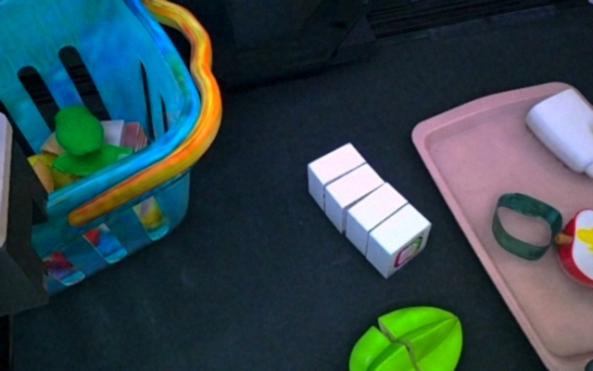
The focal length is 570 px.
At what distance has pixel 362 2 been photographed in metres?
0.499

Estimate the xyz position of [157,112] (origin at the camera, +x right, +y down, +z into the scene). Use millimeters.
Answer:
(-101, -53, 412)

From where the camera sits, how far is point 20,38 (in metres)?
0.392

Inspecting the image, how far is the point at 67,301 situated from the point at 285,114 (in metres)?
0.225

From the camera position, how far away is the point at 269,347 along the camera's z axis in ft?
1.218

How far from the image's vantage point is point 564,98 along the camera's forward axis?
1.433ft

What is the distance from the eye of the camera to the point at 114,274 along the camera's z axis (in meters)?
0.406

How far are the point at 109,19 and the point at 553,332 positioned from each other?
36.8 cm

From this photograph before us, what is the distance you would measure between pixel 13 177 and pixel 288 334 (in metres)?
0.274

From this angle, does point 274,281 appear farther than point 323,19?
No

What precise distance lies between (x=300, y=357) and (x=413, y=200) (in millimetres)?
146

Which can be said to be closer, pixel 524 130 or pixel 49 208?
pixel 49 208

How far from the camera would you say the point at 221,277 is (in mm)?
401

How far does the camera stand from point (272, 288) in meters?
0.394

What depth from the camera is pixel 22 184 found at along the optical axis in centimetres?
13.3

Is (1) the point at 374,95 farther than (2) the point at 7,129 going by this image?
Yes

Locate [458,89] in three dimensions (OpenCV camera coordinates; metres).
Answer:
(0.140, -0.083, 0.490)
